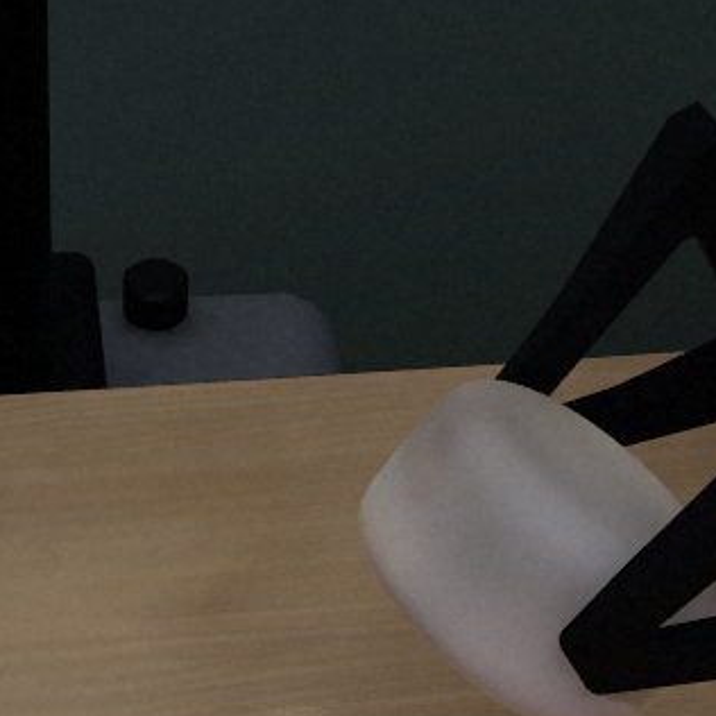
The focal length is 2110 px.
Tell me: the white rounded disc at <486, 572> or the spot at pixel <53, 660>, which is nearer the camera?
white rounded disc at <486, 572>

distance camera the spot at pixel <583, 390>
Measure in centimetres. Leave out the unit.
65.0

Which of the spot at pixel <10, 139> and the spot at pixel <46, 683> is the camera farther from?
spot at pixel <10, 139>

